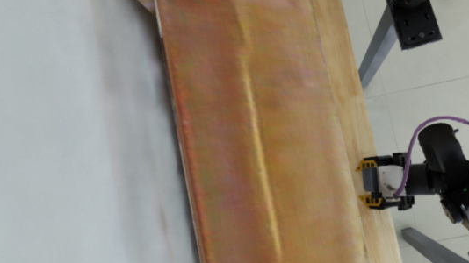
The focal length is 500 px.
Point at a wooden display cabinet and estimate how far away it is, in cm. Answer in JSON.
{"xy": [243, 77], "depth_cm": 61.8}
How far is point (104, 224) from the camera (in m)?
0.616
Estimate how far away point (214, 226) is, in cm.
60.3
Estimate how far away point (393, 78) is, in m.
1.996
